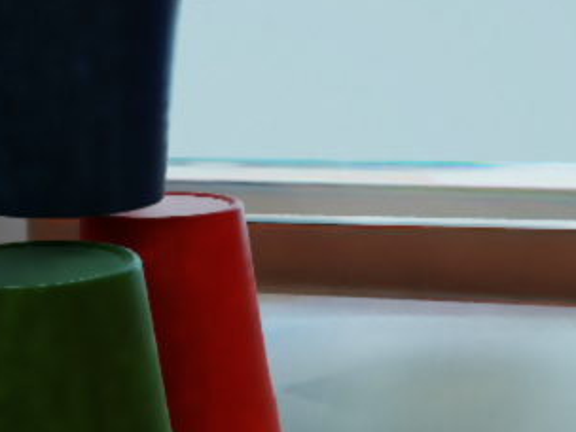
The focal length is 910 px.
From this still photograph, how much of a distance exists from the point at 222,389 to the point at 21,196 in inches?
3.49

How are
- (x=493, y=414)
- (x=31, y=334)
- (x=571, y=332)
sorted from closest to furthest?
1. (x=31, y=334)
2. (x=493, y=414)
3. (x=571, y=332)

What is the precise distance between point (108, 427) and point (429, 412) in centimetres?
37.5

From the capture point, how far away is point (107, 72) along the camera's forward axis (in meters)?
0.23

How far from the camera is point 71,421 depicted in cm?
19.4

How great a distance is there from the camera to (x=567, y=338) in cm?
68.6

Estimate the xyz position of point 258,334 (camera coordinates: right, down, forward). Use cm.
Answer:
(-1.0, 3.9, 29.6)

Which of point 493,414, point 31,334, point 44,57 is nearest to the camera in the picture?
point 31,334

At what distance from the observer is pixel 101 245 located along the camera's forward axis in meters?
0.23

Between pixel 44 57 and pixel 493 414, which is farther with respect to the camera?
pixel 493 414

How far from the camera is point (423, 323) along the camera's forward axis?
724 mm

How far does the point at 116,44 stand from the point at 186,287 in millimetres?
79

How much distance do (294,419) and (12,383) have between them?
0.36 metres

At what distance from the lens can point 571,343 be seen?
2.207 feet

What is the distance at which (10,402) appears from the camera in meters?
0.19

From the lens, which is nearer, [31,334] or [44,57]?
[31,334]

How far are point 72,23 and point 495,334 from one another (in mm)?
535

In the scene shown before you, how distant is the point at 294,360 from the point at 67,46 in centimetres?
44.1

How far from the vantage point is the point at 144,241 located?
27.0cm

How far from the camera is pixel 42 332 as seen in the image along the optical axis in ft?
0.62

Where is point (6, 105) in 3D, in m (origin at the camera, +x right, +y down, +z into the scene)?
(-0.071, -0.028, 0.227)

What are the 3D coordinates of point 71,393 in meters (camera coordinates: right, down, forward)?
(-0.047, 0.038, 0.193)
